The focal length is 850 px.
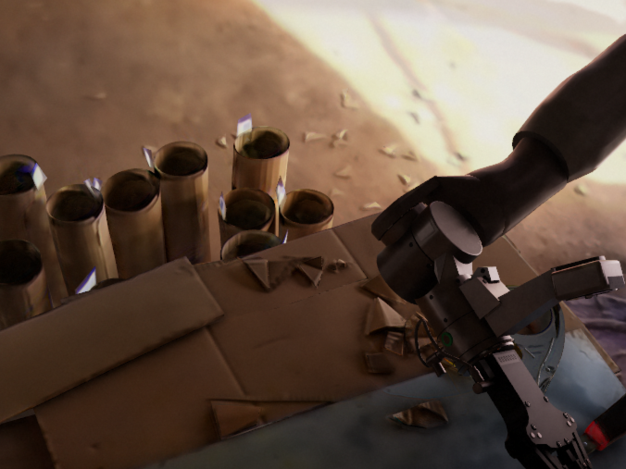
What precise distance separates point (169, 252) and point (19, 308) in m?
0.366

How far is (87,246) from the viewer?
1.674 m

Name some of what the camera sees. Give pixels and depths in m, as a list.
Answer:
- narrow cardboard strip (131, 308): 1.043 m
- folded cardboard scrap (432, 413): 0.940 m
- flat cardboard sheets (159, 408): 0.951 m

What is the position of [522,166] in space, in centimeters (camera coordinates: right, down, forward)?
(20.7, -6.7, 83.5)

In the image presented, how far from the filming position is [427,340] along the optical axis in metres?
1.020

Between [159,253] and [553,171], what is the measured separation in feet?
3.860

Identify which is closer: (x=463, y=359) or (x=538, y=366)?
(x=463, y=359)

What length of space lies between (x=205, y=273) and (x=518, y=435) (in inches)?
19.83

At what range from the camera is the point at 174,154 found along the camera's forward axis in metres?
1.878

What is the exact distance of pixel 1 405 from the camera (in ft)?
3.108

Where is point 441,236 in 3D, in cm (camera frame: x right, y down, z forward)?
(11.6, 0.2, 76.7)

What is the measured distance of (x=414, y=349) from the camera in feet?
3.303

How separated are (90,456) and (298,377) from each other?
0.242m

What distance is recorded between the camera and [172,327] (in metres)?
1.023

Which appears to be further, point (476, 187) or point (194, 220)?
point (194, 220)

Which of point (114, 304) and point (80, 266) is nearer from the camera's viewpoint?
point (114, 304)

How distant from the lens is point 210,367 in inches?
38.97

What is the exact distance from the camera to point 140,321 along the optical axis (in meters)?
1.029
